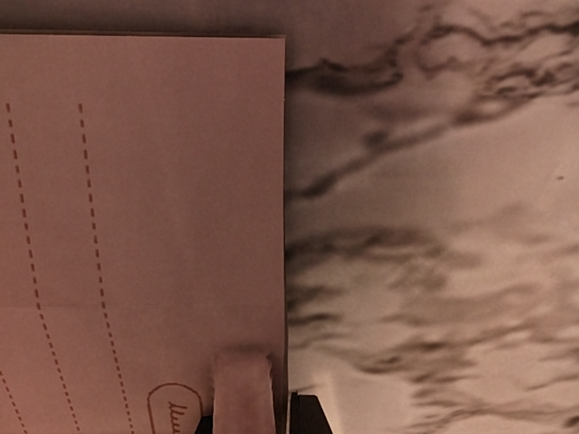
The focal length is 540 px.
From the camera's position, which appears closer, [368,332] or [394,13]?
[394,13]

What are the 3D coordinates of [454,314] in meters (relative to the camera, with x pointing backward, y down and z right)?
(-0.129, 0.023, 0.039)

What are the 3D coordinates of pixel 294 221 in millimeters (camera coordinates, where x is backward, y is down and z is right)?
(-110, 1, 1)

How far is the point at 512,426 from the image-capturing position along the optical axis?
15.5 cm

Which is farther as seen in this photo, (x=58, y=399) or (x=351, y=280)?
(x=351, y=280)

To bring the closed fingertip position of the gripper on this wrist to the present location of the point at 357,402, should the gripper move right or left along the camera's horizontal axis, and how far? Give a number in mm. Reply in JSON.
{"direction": "right", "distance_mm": 26}

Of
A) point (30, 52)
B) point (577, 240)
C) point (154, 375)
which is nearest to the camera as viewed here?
point (30, 52)

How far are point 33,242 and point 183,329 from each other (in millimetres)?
24

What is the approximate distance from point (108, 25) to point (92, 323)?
0.155 feet

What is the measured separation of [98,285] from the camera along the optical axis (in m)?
0.073

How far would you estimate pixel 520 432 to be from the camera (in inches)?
6.18

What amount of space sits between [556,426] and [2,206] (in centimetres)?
15.7

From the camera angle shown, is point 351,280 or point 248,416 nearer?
point 248,416

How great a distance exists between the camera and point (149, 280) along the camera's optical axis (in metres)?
0.073

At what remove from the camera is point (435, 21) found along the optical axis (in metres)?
0.090

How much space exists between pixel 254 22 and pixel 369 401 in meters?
0.102

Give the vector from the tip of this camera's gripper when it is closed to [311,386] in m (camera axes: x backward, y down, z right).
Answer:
(-0.043, 0.005, 0.014)

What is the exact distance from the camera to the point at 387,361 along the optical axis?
0.445 feet

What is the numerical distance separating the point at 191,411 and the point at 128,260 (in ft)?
0.106

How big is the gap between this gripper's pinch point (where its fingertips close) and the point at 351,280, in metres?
0.041

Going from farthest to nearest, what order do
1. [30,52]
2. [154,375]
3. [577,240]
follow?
[577,240] → [154,375] → [30,52]

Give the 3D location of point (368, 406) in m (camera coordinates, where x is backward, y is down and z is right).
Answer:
(-0.145, 0.051, 0.021)

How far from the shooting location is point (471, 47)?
0.306ft

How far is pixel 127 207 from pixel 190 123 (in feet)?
0.046

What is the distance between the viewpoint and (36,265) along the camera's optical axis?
71 mm

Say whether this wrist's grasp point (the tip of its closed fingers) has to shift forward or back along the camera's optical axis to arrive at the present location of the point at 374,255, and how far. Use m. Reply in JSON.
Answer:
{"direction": "forward", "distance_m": 0.022}

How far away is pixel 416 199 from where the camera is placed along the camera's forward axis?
0.110m
